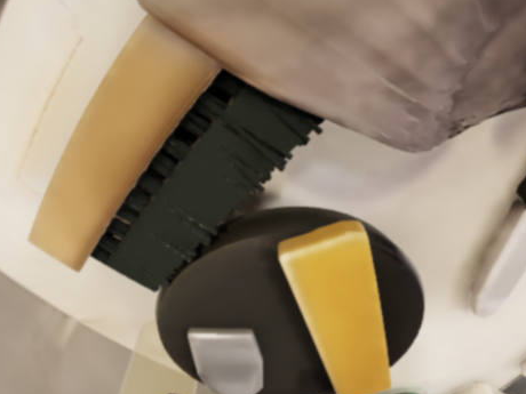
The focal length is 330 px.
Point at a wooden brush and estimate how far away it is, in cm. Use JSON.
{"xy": [202, 145], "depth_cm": 6.9}
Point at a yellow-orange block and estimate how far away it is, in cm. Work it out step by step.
Pixel: (359, 352)
Opposite edges: (306, 323), (379, 300)
Size in the image = sqrt((379 - 306)^2 + (323 - 300)^2) = 77 px
Actual size ≈ 2.3 cm
Depth = focal length * actual size / size in the image = 330 * 2.3 / 77 = 9.9 cm
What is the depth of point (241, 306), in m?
0.099
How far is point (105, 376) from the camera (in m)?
0.160
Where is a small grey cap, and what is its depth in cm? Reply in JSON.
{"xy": [230, 377], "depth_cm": 11.7}
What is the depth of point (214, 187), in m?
0.075
